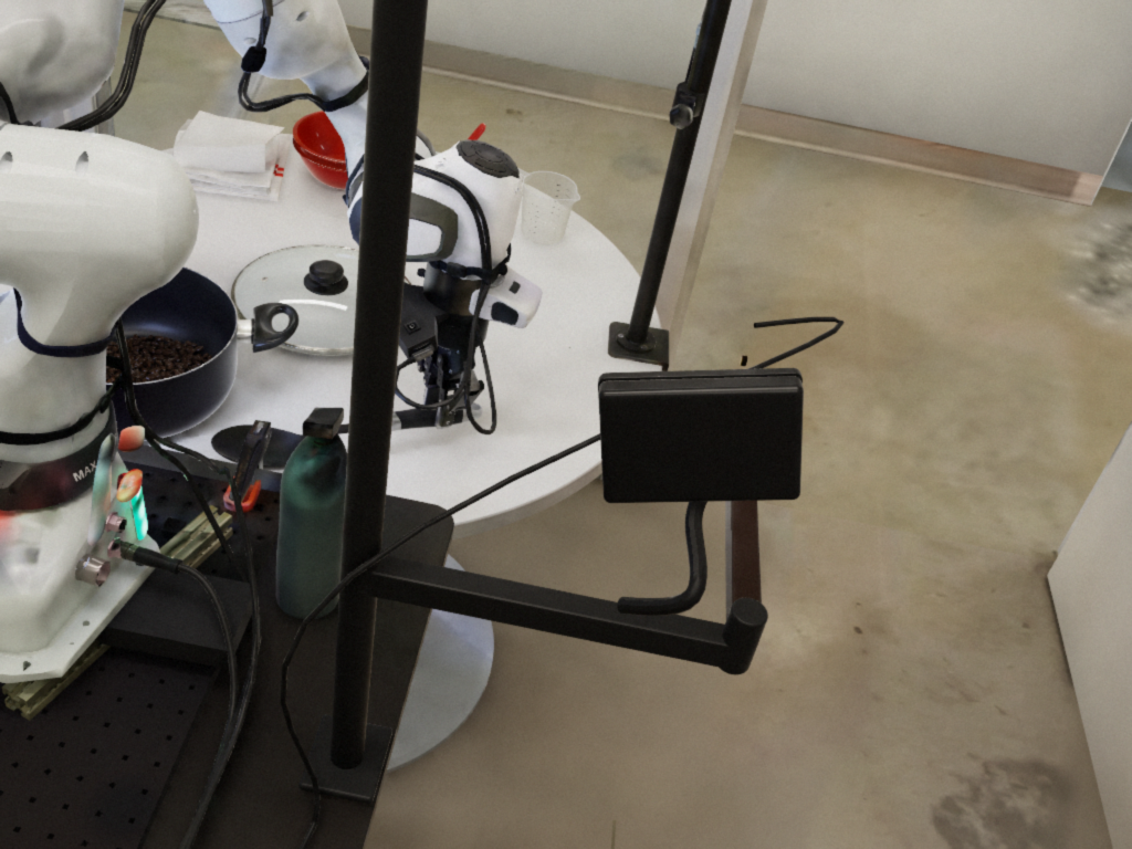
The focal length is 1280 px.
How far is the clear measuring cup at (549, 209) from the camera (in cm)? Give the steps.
Real span ≈ 11.1 cm
Edges: (548, 171), (551, 244)
Span in the image = sqrt((551 - 548)^2 + (244 - 171)^2) = 73 px
Depth = focal length * real span / span in the image = 1280 * 11.1 / 73 = 194.6 cm
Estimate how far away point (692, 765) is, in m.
2.146
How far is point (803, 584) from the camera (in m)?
2.510
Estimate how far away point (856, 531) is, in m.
2.651
